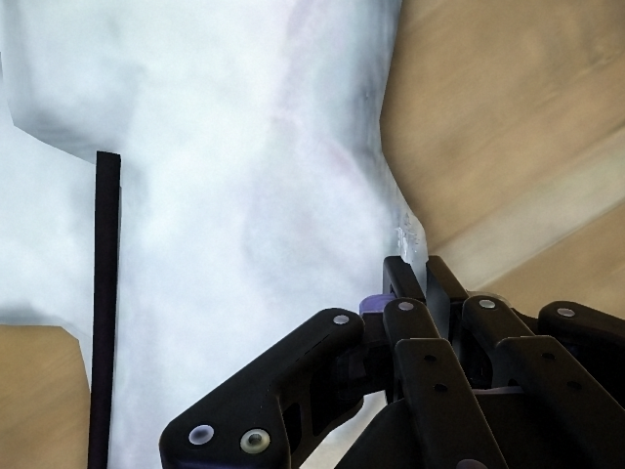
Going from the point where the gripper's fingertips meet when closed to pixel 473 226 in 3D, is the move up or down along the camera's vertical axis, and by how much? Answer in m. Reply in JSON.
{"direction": "up", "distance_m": 0.020}

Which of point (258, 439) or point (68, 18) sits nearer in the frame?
point (258, 439)

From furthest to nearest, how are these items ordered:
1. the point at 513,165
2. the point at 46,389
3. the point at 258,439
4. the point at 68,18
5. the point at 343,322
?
the point at 46,389 > the point at 513,165 > the point at 68,18 > the point at 343,322 > the point at 258,439

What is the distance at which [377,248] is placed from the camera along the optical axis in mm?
167

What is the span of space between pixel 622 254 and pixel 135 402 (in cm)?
22.1

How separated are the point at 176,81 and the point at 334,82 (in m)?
0.06

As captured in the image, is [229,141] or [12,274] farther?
[12,274]

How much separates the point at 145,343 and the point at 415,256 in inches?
4.75

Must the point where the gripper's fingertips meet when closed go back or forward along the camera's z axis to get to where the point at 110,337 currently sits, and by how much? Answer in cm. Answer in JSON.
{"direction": "forward", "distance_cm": 2.4}

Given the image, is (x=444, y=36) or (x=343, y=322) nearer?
(x=343, y=322)

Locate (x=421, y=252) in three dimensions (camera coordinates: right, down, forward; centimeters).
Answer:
(3.7, 0.6, 15.3)

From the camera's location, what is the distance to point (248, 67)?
6.10 inches

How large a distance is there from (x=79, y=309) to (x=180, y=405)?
6.1cm

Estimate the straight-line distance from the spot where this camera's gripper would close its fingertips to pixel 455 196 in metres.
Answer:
0.04

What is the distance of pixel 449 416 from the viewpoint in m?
0.08

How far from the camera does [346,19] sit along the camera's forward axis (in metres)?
0.15

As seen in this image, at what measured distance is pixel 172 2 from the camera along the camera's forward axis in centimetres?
15.0

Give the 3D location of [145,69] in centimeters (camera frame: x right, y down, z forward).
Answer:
(-5.8, -5.8, 15.6)

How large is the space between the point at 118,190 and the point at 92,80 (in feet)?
0.13

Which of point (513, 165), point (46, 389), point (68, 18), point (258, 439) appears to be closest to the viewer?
point (258, 439)

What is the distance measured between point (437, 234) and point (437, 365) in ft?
0.34

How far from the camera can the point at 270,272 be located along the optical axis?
0.590 feet

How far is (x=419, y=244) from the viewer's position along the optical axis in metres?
0.15

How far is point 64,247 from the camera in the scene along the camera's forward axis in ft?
0.60

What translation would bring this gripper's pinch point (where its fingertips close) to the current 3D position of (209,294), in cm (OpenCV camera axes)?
(-7.9, 0.8, 1.7)

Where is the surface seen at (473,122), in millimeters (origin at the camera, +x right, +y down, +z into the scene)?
(61, -43, 171)

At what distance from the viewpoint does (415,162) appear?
176mm
